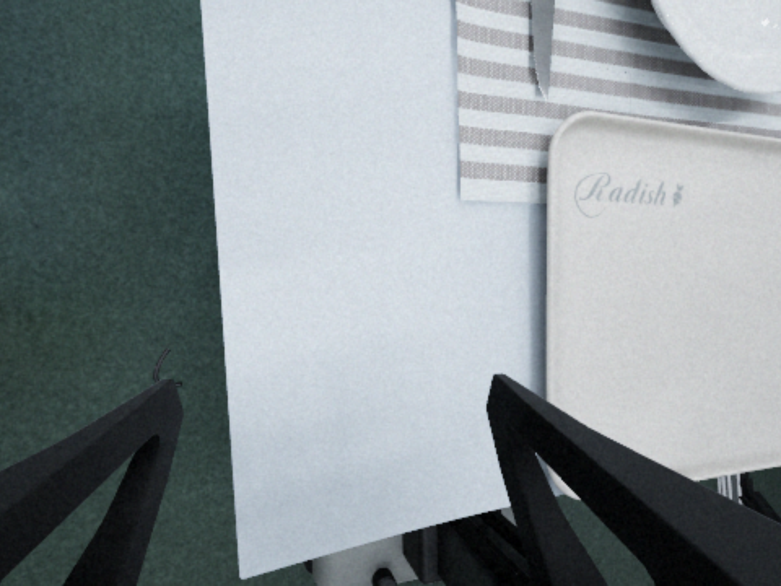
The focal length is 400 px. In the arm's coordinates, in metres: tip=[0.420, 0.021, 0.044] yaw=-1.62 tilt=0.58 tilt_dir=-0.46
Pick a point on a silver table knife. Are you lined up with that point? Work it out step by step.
Silver table knife: pixel (541, 25)
Spot straight below the gripper: (286, 342)
Offset right in the image ≈ 0.173 m
Offset up in the image ≈ 0.207 m
Image right, in the arm's axes = (cos(yaw), sin(yaw)) = (cos(-1.62), sin(-1.62)) = (-0.049, -0.999)
Image up, in the arm's axes = (-sin(yaw), cos(yaw)) = (0.999, -0.049)
Move = offset right * image right + offset up * image up = 0.173 * (-0.049, -0.999) + 0.207 * (0.999, -0.049) = (0.198, -0.183) m
New position = tip + move = (0.420, 0.021) + (0.198, -0.183) = (0.618, -0.162) m
Distance to move = sqrt(0.198^2 + (-0.183)^2) = 0.270 m
Lined up (within 0.02 m)? 0.270 >= 0.02, so no
